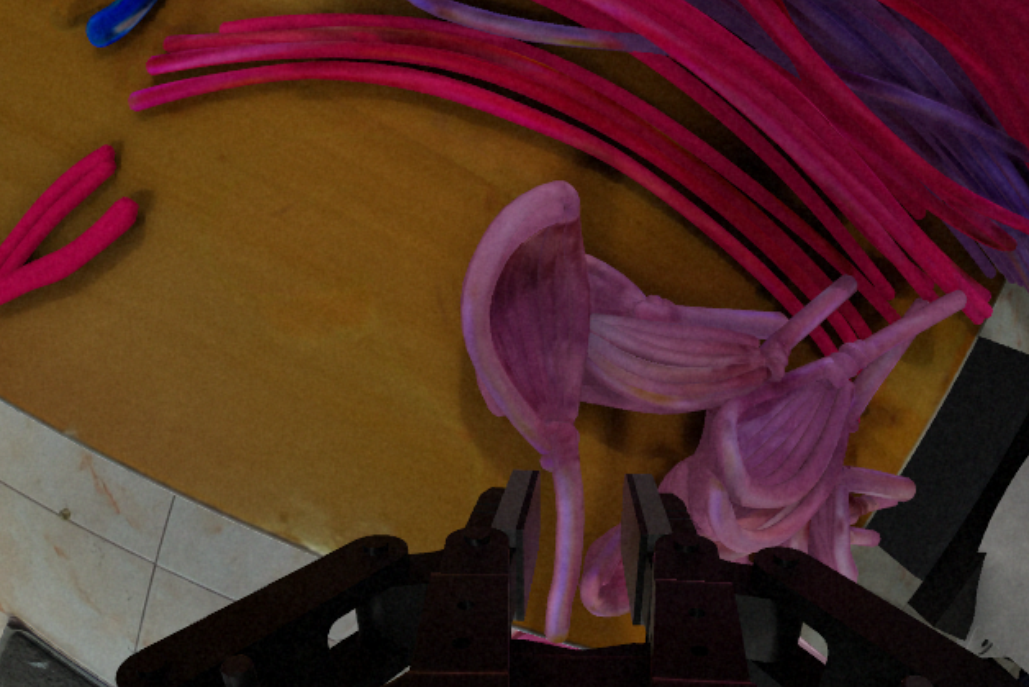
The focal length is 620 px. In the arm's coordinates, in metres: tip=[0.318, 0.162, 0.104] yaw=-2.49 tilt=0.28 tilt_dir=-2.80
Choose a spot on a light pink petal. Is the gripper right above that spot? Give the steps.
Light pink petal: pixel (533, 291)
Spot straight below the gripper: (562, 482)
Error right in the picture ≈ -0.005 m
Error up in the picture ≈ 0.050 m
Picture right, in the arm's axes = (cos(yaw), sin(yaw)) = (cos(-2.49), sin(-2.49)) = (-0.795, -0.606)
Picture up, in the arm's axes = (-sin(yaw), cos(yaw)) = (0.606, -0.795)
Move = error right · picture right + error up · picture up = -0.005 · (-0.795, -0.606) + 0.050 · (0.606, -0.795) = (0.034, -0.037) m
Goal = tip + move = (0.318, 0.162) + (0.034, -0.037) = (0.352, 0.125) m
Length of the move = √(0.034² + (-0.037)²) = 0.050 m
Lined up (within 0.02 m)? 0.050 ≥ 0.02, so no
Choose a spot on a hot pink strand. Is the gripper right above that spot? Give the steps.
Hot pink strand: pixel (715, 58)
Spot straight below the gripper: (562, 482)
Error right in the picture ≈ 0.038 m
Error up in the picture ≈ 0.116 m
Picture right, in the arm's axes = (cos(yaw), sin(yaw)) = (cos(-2.49), sin(-2.49)) = (-0.795, -0.606)
Picture up, in the arm's axes = (-sin(yaw), cos(yaw)) = (0.606, -0.795)
Move = error right · picture right + error up · picture up = 0.038 · (-0.795, -0.606) + 0.116 · (0.606, -0.795) = (0.040, -0.115) m
Goal = tip + move = (0.318, 0.162) + (0.040, -0.115) = (0.358, 0.047) m
Length of the move = √(0.040² + (-0.115)²) = 0.122 m
Lined up (within 0.02 m)? 0.122 ≥ 0.02, so no
